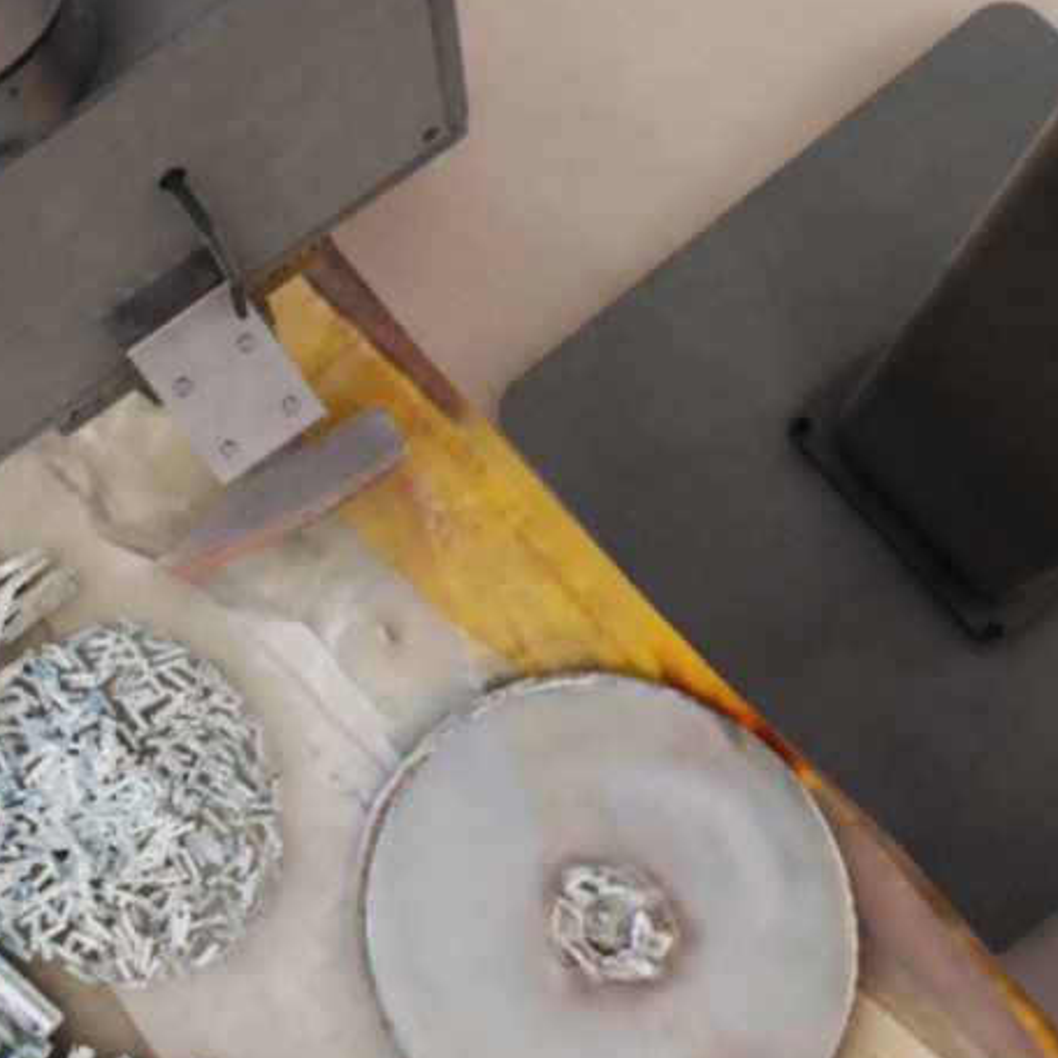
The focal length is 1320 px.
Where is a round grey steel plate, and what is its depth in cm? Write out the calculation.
Position in the image: (639, 831)
Edges: (366, 932), (857, 932)
Size in pixels = 857 - 366 = 491 px
Actual size ~ 12.6 cm
Distance from the camera = focal length * actual size / size in pixels = 1320 * 12.6 / 491 = 33.9 cm
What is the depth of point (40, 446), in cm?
39.4
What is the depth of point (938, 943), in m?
0.343
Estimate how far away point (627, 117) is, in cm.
99.2
